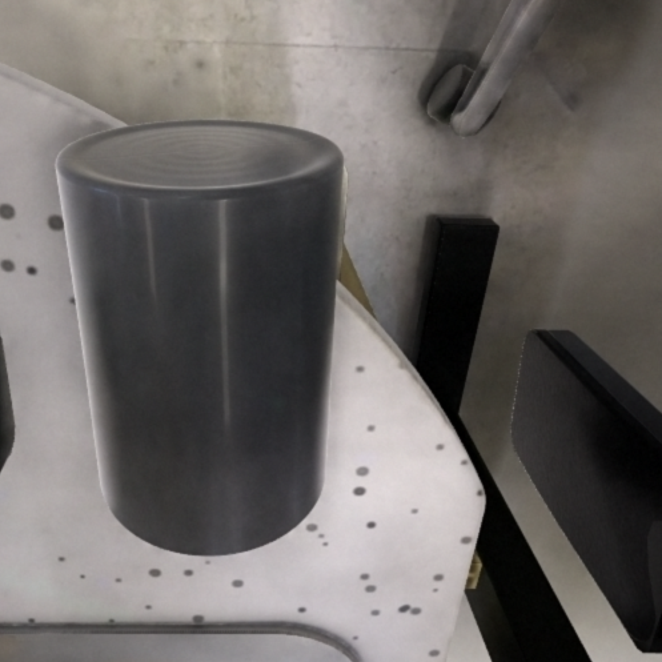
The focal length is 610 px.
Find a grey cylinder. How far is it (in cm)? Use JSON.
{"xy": [192, 208], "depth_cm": 7.3}
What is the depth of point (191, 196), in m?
0.07
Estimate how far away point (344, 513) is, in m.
0.15
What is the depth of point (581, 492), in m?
0.08
